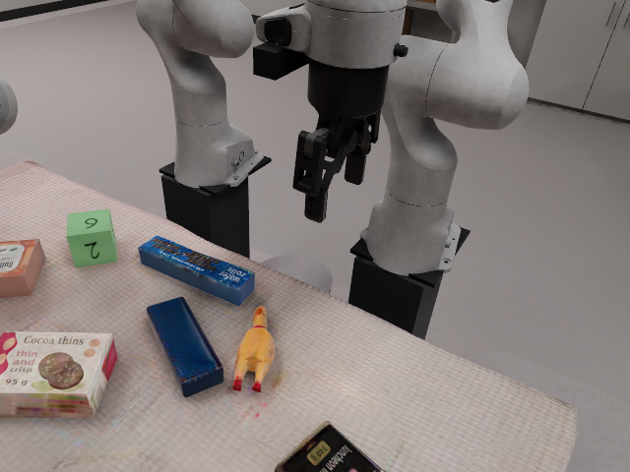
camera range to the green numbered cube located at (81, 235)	84 cm.
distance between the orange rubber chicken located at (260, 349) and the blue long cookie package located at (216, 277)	17 cm.
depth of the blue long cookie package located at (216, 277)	81 cm.
